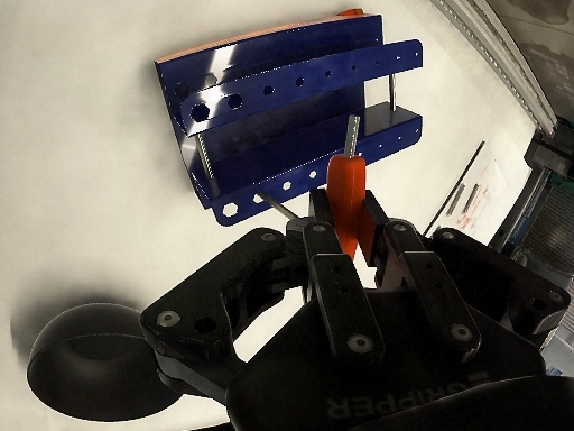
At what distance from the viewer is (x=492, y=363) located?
6.7cm

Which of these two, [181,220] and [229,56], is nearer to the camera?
[229,56]

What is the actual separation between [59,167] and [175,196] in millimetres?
104

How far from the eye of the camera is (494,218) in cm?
64.7

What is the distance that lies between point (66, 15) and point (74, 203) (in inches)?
5.85

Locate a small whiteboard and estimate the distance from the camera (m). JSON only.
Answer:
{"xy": [488, 194], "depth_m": 0.571}

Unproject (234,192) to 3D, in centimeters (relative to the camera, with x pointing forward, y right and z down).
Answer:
(21.6, -3.4, -1.5)

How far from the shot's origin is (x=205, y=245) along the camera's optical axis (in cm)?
32.9

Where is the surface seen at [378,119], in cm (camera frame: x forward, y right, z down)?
(26.8, 7.6, -8.0)

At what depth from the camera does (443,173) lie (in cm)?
46.5

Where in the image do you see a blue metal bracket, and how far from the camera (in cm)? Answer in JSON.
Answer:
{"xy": [279, 113], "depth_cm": 29.1}

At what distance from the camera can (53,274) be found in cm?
26.1

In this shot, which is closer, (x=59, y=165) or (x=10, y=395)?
(x=59, y=165)

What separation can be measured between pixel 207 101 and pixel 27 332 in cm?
31.3

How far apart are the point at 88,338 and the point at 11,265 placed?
12.4 centimetres

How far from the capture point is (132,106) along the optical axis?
0.751 feet

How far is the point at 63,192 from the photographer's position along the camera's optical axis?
23.3 centimetres

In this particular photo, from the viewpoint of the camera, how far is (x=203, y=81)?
21.3 cm

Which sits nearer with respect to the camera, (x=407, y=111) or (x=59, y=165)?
(x=59, y=165)
